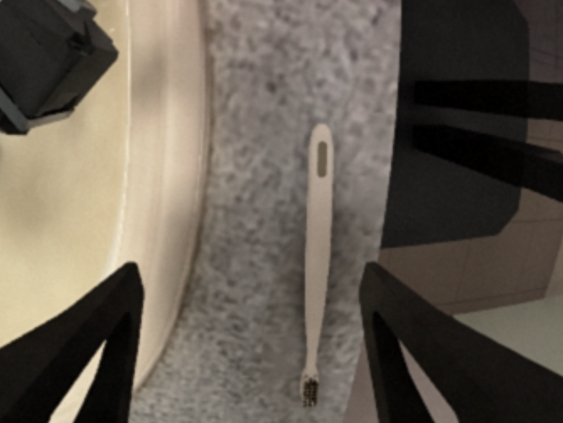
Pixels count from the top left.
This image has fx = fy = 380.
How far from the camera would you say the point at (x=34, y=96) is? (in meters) About 0.061 meters
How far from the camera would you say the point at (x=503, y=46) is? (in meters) About 0.718 meters
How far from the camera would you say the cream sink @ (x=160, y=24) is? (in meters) About 0.154 meters
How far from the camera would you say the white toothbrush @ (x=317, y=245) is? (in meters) About 0.194 meters
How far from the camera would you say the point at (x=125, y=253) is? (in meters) About 0.194 meters
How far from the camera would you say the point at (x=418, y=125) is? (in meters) About 0.741 meters
